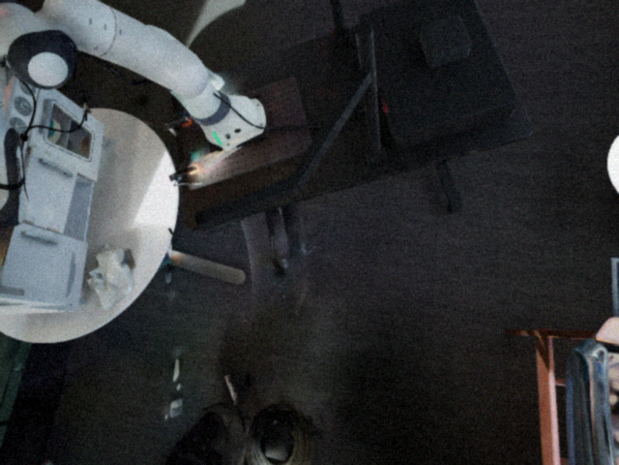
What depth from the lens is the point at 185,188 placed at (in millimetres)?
1335

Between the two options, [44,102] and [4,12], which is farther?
[44,102]

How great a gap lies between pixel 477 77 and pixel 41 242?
145.4cm

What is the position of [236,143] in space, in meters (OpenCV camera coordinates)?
(-0.248, -0.301, 1.281)

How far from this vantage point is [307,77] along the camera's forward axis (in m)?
1.35

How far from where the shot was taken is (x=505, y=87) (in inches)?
42.96

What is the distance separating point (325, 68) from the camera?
4.420ft

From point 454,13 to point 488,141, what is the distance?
0.43 metres

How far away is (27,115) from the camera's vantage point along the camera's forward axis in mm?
1208

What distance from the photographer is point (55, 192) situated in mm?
1277

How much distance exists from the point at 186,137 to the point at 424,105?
0.83m

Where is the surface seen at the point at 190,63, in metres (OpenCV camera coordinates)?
(-0.296, -0.418, 0.933)

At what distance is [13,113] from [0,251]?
46.8 centimetres

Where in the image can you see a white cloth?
(110, 287)

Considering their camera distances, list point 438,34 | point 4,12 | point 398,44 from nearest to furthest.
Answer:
1. point 4,12
2. point 438,34
3. point 398,44

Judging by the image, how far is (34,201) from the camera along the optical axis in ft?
3.94

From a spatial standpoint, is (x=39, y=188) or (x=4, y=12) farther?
(x=39, y=188)

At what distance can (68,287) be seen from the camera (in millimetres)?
1308
